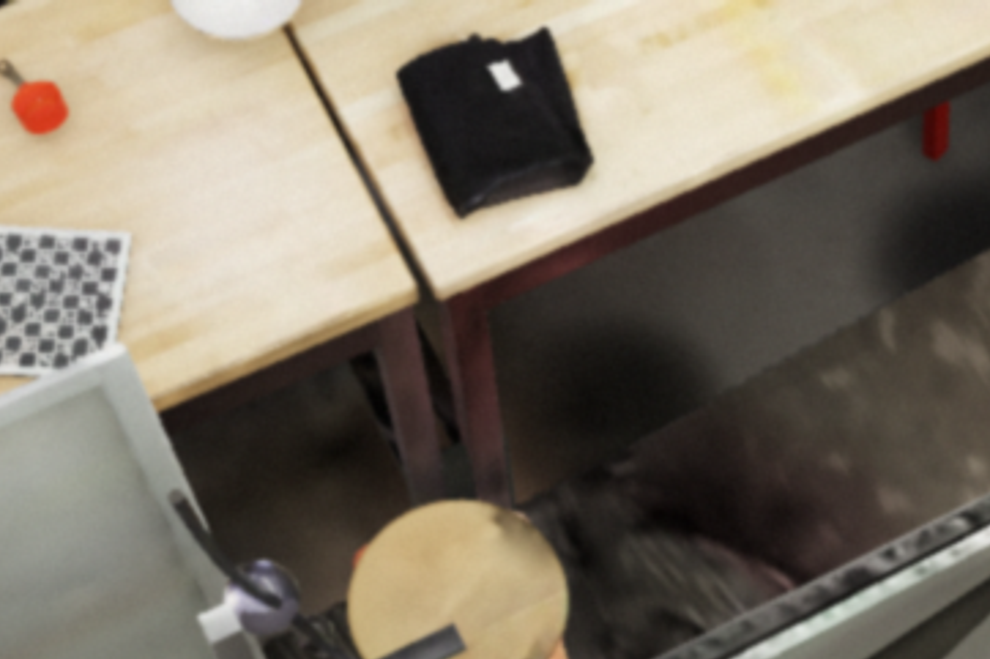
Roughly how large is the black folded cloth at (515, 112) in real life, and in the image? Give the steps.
Real span ~ 19.9 cm
Endpoints: (421, 144), (571, 94)
Apparent span = sqrt((571 - 421)**2 + (144 - 94)**2) = 158 px
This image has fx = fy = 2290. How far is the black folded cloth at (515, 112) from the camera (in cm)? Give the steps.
Depth = focal length * real span / apparent span = 2290 * 19.9 / 158 = 288.4 cm
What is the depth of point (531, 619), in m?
2.899
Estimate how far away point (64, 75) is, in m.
2.891
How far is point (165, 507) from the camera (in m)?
2.620
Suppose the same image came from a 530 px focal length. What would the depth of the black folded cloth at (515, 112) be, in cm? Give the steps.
Depth = focal length * real span / apparent span = 530 * 19.9 / 158 = 66.8 cm
